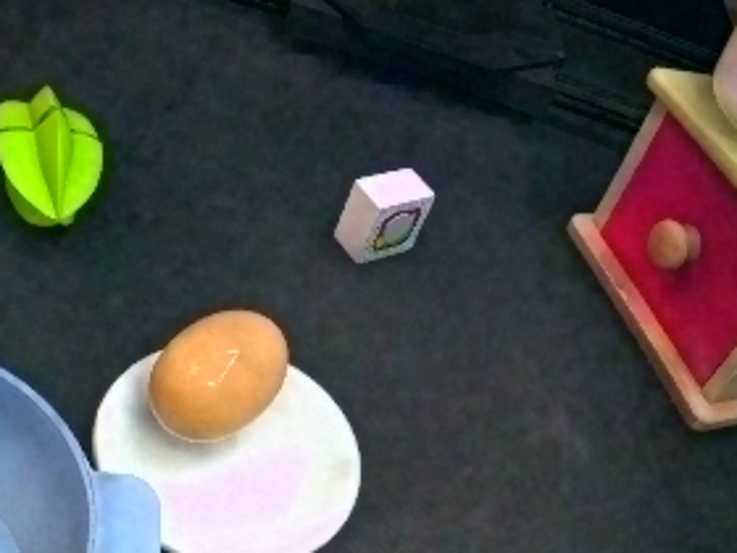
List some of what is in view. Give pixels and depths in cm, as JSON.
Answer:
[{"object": "toy box", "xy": [690, 240], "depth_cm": 41.9}]

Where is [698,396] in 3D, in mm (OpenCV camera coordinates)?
(167, 62, 419)

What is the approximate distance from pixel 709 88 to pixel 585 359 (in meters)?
0.157

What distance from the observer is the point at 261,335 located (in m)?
0.312

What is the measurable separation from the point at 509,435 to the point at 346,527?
9.4 centimetres

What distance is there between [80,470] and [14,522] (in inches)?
1.98

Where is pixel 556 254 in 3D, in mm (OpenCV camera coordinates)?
(106, -11, 485)

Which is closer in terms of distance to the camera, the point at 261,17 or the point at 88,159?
the point at 88,159

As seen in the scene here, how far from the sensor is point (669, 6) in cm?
74.6

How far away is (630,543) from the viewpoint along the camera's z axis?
1.163 feet

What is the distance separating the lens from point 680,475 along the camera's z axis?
0.392m

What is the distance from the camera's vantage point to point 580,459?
0.380 m

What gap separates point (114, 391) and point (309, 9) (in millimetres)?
315

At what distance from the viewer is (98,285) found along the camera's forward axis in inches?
14.18

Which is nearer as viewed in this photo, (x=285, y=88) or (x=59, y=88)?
(x=59, y=88)

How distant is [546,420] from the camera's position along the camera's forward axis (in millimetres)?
391

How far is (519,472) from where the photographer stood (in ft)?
1.195
